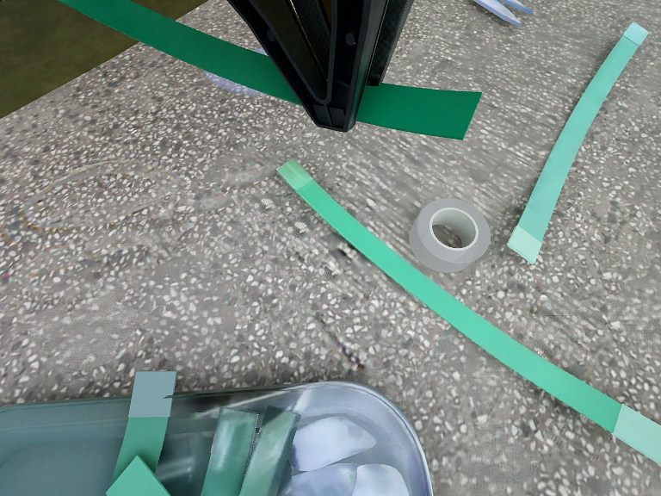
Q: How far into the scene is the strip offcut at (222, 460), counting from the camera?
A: Approximately 4.8 in.
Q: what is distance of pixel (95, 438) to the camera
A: 5.3 in from the camera.
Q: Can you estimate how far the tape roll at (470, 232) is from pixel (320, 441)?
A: approx 5.3 in
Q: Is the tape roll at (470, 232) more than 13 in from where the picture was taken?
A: nope
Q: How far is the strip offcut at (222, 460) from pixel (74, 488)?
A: Looks like 2.8 in.
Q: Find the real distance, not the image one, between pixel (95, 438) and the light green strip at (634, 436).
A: Around 9.5 in.
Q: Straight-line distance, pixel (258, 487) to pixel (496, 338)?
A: It comes to 5.2 in.
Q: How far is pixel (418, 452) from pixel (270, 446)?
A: About 2.4 in apart.
